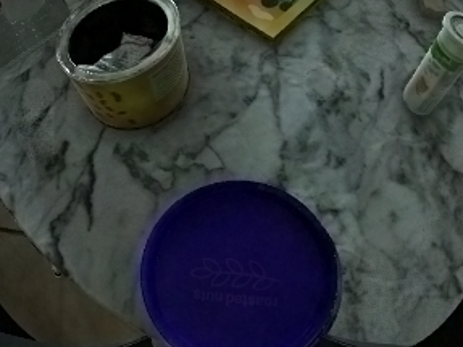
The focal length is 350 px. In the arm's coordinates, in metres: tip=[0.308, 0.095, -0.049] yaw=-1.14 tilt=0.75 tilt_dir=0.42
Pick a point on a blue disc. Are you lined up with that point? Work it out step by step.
Blue disc: pixel (239, 291)
Spot straight below the gripper: (234, 344)
Gap right in the picture ~ 0.003 m
Gap up in the picture ~ 0.025 m
Picture right, in the arm's axes = (cos(yaw), sin(yaw)) = (cos(-1.14), sin(-1.14)) = (0.418, -0.909)
Picture up, in the arm's axes = (-sin(yaw), cos(yaw)) = (0.909, 0.418)
Move = gap right * picture right + gap up * picture up = 0.003 * (0.418, -0.909) + 0.025 * (0.909, 0.418) = (0.024, 0.008) m
New position = tip + move = (0.308, 0.095) + (0.024, 0.008) = (0.332, 0.103) m
Length of the move = sqrt(0.024**2 + 0.008**2) = 0.025 m
Lined up (within 0.02 m)? 0.025 >= 0.02, so no
